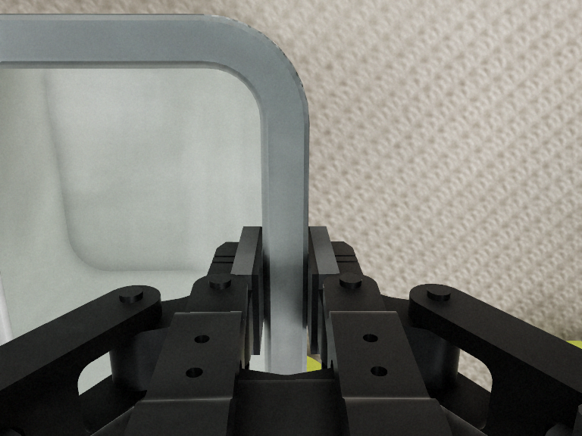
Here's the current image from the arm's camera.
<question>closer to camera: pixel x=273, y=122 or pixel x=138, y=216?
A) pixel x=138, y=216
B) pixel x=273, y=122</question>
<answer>B</answer>
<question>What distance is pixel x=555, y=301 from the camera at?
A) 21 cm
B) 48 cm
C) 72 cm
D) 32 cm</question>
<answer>D</answer>
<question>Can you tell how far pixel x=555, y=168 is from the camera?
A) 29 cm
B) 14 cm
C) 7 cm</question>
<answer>A</answer>
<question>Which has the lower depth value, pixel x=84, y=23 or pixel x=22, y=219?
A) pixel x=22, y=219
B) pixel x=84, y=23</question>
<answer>B</answer>
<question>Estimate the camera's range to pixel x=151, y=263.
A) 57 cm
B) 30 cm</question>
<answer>B</answer>
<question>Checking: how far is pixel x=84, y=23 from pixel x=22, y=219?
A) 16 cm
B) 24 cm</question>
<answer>A</answer>
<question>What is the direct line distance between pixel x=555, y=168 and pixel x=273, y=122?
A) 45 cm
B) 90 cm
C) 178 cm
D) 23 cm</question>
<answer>D</answer>
